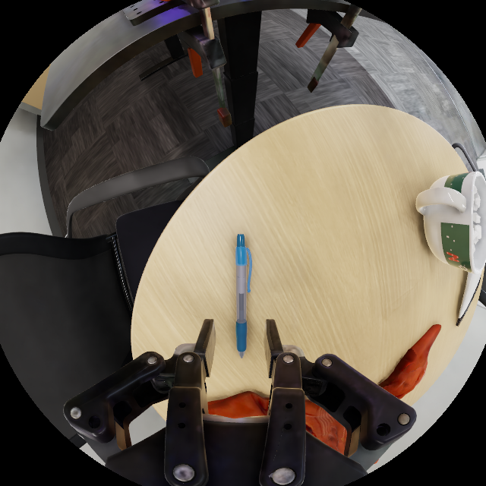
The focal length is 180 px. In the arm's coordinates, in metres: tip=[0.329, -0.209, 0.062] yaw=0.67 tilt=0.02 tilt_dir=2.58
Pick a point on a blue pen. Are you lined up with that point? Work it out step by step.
Blue pen: pixel (241, 342)
Spot straight below the gripper: (240, 304)
Gap right in the image ~ 0.001 m
Gap up in the image ~ -0.044 m
Image right, in the arm's axes = (cos(yaw), sin(yaw)) = (cos(0.67), sin(0.67)) = (0.784, 0.621)
Image up, in the arm's axes = (-sin(yaw), cos(yaw)) = (-0.621, 0.784)
Move = gap right * image right + gap up * image up = 0.001 * (0.784, 0.621) + (-0.044) * (-0.621, 0.784) = (0.028, -0.034) m
New position = tip + move = (0.329, -0.209) + (0.028, -0.034) = (0.357, -0.243) m
Distance to move = sqrt(0.028**2 + (-0.034)**2) = 0.044 m
Lined up (within 0.02 m)? 0.044 >= 0.02, so no
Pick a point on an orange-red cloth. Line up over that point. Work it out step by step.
Orange-red cloth: pixel (393, 379)
Spot straight below the gripper: (240, 304)
Gap right in the image ~ 0.267 m
Gap up in the image ~ -0.183 m
Image right, in the arm's axes = (cos(yaw), sin(yaw)) = (cos(0.67), sin(0.67)) = (0.784, 0.621)
Image up, in the arm's axes = (-sin(yaw), cos(yaw)) = (-0.621, 0.784)
Move = gap right * image right + gap up * image up = 0.267 * (0.784, 0.621) + (-0.183) * (-0.621, 0.784) = (0.323, 0.022) m
New position = tip + move = (0.329, -0.209) + (0.323, 0.022) = (0.652, -0.187) m
Distance to move = sqrt(0.323**2 + 0.022**2) = 0.324 m
Lined up before moving (within 0.02 m)? 0.324 >= 0.02, so no
